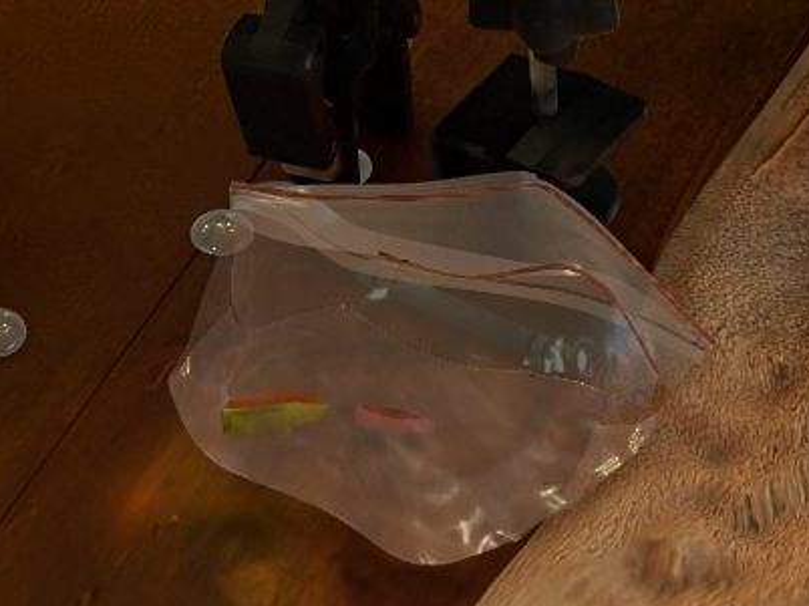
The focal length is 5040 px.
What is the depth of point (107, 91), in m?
1.699
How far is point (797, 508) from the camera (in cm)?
152.6
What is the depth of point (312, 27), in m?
1.554
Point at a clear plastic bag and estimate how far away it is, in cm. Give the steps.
Pixel: (530, 311)
Endpoints: (223, 241), (635, 453)
Apparent size = sqrt((635 - 223)^2 + (453 - 241)^2) = 463 px
Physical size: about 14.6 cm
Depth = focal length * physical size / apparent size = 5040 * 14.6 / 463 = 158.9 cm
